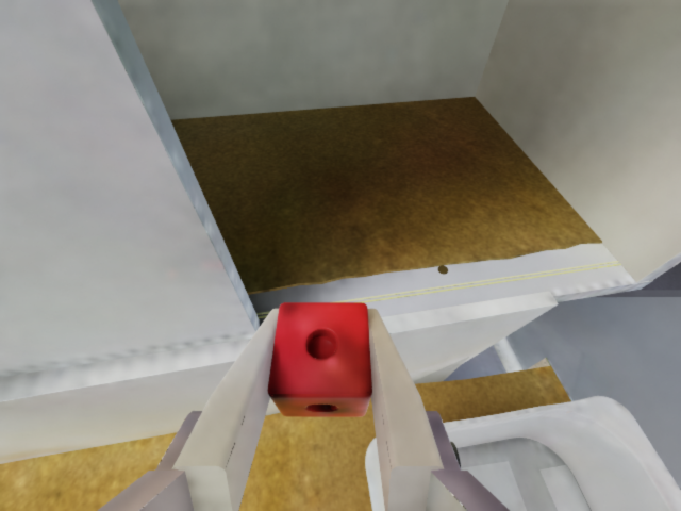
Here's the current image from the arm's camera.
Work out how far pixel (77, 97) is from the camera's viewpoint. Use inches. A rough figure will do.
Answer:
4 in
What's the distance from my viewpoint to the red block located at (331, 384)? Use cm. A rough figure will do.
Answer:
10 cm
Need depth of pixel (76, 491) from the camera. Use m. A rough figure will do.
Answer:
0.37 m
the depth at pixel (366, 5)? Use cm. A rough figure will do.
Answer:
36 cm
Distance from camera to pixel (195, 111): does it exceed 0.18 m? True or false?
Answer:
true
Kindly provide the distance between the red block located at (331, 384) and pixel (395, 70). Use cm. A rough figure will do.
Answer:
45 cm
